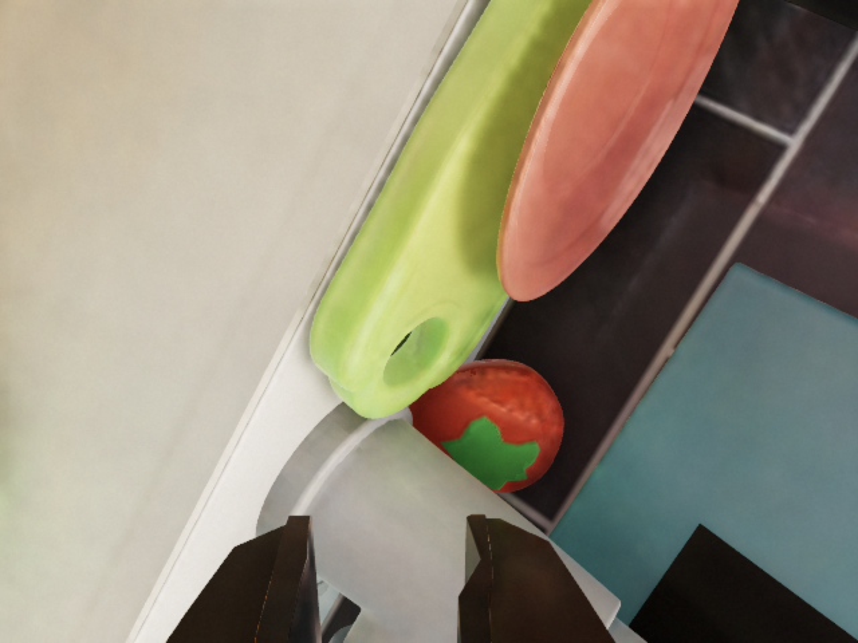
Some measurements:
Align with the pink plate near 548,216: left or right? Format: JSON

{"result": "right"}

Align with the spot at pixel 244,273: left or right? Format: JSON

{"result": "left"}

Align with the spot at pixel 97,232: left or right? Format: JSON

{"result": "left"}

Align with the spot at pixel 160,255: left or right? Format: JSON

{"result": "left"}

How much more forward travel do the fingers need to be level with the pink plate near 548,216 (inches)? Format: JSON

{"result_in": 3.6}

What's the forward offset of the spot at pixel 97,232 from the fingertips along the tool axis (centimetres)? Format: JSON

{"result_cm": 7.6}

